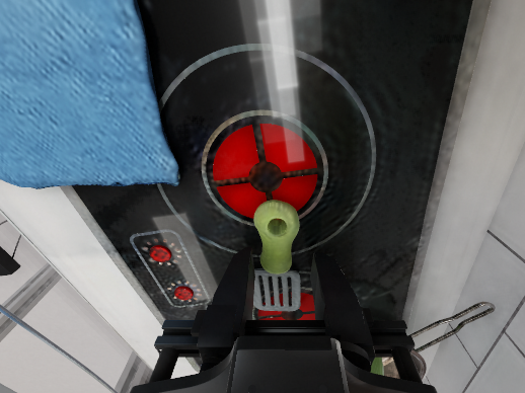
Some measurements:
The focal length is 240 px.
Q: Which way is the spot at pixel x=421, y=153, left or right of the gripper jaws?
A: right
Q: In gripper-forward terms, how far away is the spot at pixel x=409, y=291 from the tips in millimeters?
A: 15
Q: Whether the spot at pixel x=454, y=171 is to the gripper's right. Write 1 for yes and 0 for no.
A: 1
